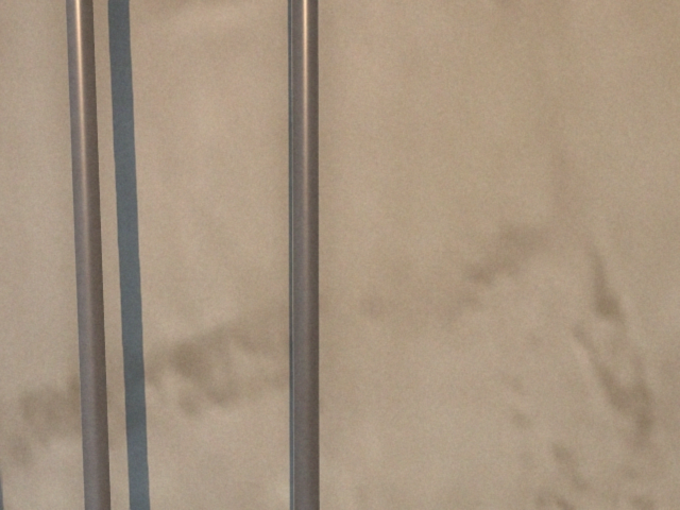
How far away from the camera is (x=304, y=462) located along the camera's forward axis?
0.609 ft

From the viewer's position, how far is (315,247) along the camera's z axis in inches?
7.22

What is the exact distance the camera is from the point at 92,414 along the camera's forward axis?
0.605ft

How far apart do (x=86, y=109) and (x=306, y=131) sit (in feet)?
0.169

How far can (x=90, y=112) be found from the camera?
181 millimetres

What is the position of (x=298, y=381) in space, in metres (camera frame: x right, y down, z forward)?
(-0.010, 0.030, 0.185)

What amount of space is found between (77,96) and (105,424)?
7.8cm

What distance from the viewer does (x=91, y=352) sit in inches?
7.23

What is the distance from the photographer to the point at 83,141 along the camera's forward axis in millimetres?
181

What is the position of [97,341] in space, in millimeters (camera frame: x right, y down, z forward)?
(-58, 21, 184)

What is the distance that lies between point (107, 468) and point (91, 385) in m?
0.021

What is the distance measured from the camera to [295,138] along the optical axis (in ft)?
0.596

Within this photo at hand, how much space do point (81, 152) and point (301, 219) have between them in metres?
0.053

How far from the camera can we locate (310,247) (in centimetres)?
18.3

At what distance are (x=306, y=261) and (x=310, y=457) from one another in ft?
0.154

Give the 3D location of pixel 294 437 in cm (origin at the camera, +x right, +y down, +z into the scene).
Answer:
(-1.1, 4.4, 18.7)

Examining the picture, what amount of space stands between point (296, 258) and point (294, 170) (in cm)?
2.1

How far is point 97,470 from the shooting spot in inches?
7.30
